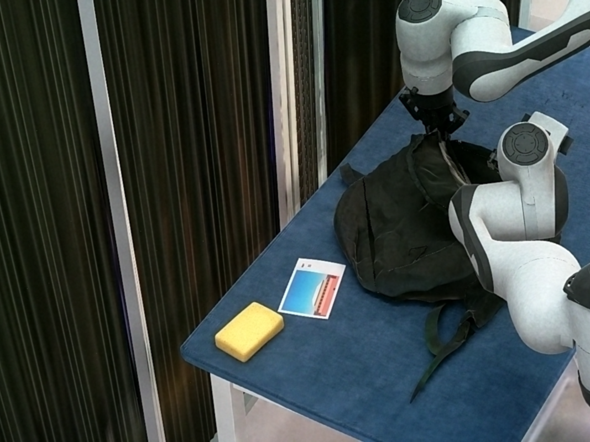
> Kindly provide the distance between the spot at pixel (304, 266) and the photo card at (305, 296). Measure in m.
0.08 m
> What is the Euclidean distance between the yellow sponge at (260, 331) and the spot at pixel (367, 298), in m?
0.21 m
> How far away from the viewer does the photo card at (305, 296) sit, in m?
2.44 m
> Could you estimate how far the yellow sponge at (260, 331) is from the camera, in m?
2.34 m
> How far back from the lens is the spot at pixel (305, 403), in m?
2.26 m
